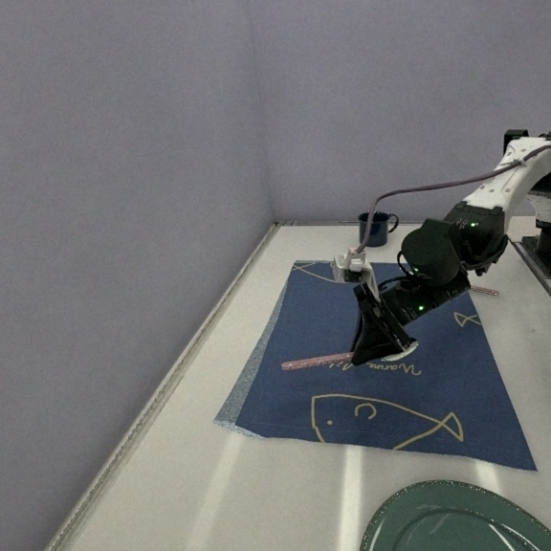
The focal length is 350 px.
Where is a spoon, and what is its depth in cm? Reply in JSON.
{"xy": [291, 364], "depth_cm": 54.2}
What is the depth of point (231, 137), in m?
0.923
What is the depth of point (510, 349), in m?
0.615
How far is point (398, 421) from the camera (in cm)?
50.9
